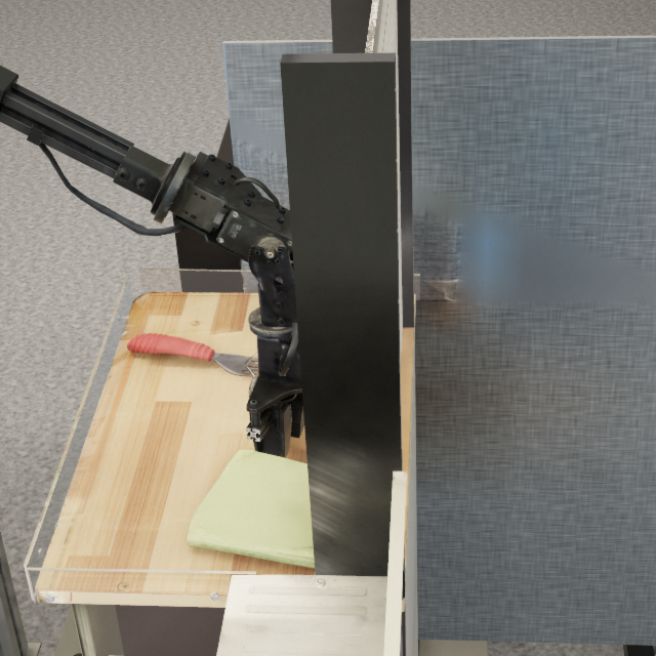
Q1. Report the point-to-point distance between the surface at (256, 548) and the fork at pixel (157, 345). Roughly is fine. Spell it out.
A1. Twenty-seven centimetres.

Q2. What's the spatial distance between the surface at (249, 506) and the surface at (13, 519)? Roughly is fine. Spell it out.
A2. Eighty-seven centimetres.

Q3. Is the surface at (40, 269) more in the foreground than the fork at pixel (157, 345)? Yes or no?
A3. No.

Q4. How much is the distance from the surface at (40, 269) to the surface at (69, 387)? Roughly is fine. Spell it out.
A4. Thirty-six centimetres.

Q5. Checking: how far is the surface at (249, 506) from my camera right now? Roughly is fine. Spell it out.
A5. Ninety-seven centimetres.

